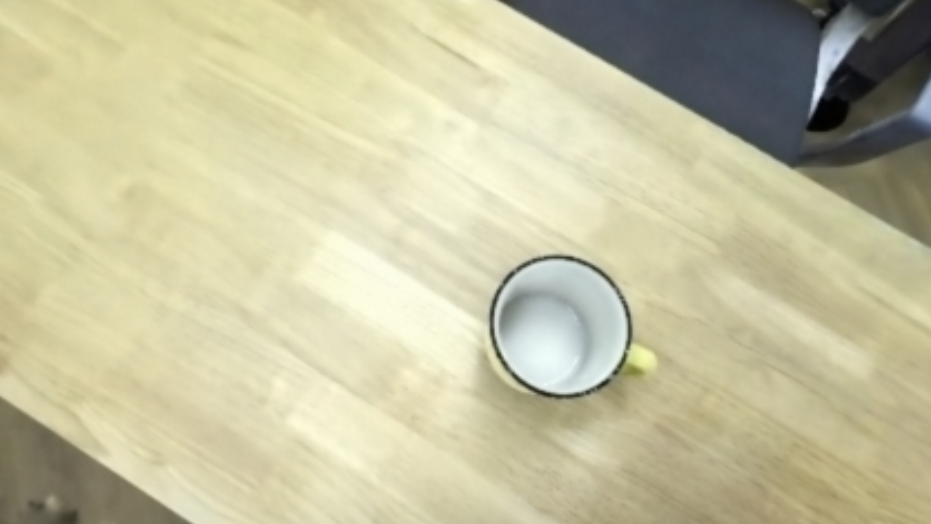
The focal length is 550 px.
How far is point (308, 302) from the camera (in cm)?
44.3
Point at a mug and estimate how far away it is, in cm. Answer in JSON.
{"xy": [575, 337], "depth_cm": 44.1}
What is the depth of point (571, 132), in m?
0.49
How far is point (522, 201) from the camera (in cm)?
47.6
